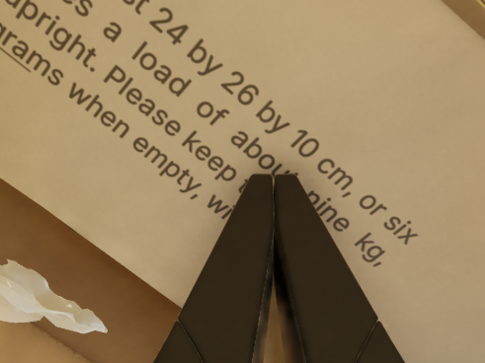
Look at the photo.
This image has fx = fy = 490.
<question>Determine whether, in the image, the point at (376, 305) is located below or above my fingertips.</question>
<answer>In the image, the point at (376, 305) is below the fingertips.</answer>
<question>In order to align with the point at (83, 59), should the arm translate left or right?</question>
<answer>The point at (83, 59)? left.</answer>
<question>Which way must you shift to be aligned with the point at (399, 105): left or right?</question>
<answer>Right, no doubt.</answer>
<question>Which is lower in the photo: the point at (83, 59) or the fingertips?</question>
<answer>In the photo, the fingertips appear lower than the point at (83, 59).</answer>
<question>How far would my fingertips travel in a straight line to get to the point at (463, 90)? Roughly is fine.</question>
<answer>About 4 cm straight-line.</answer>
